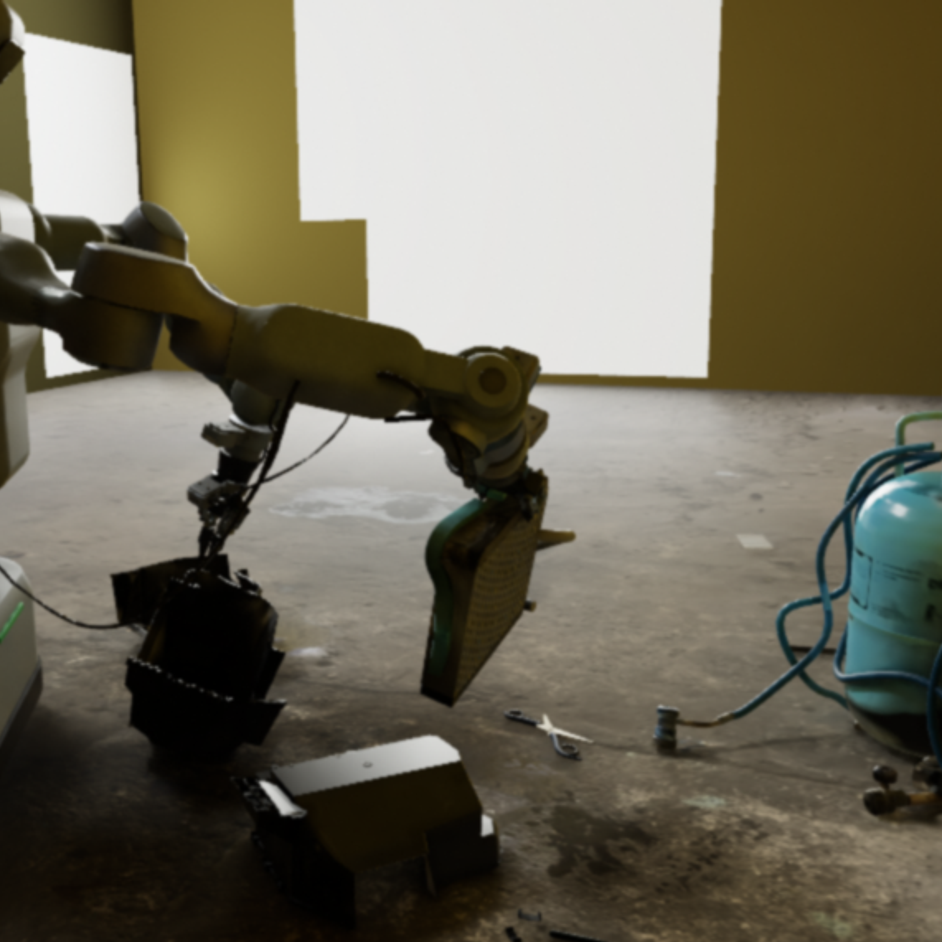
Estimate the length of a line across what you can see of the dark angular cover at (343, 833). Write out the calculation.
Physical span: about 25.7 cm
Edge pixels: (262, 865), (471, 785)
Span in pixels = sqrt((471 - 262)^2 + (865 - 785)^2) = 224 px
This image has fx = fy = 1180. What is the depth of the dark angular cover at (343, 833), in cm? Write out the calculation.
Depth = focal length * physical span / span in pixels = 1180 * 25.7 / 224 = 135.4 cm
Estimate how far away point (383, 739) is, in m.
1.712
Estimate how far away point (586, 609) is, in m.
2.277
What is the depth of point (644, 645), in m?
2.069
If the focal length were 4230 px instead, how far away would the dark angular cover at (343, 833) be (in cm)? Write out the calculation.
Depth = focal length * physical span / span in pixels = 4230 * 25.7 / 224 = 485.3 cm
